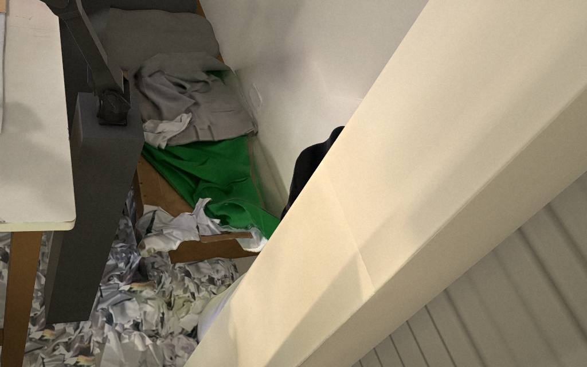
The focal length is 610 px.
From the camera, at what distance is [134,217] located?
2189mm

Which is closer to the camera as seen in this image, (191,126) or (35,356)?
(35,356)

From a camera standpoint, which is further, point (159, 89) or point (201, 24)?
point (201, 24)

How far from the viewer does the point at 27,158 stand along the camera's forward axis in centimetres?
129.3

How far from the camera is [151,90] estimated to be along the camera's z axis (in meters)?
2.424

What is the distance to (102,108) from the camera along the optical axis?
4.587 ft

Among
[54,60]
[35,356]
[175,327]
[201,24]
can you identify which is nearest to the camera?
[54,60]

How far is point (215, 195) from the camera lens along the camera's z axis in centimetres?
227.5

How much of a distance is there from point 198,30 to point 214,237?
1125 mm

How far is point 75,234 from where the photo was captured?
5.572 ft

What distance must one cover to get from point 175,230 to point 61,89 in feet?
2.528

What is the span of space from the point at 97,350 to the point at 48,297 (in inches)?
10.29

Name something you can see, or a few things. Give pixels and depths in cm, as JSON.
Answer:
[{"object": "gray cloth", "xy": [199, 93], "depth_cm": 255.4}, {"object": "white scrap", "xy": [161, 233], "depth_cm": 208.7}]

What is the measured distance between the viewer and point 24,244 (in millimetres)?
1384

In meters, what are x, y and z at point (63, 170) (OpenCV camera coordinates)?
(-0.491, -0.029, 1.310)

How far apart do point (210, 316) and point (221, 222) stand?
341 millimetres

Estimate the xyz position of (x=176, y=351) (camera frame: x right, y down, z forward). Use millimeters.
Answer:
(-423, 610, 2224)

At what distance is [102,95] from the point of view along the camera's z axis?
1.336 metres
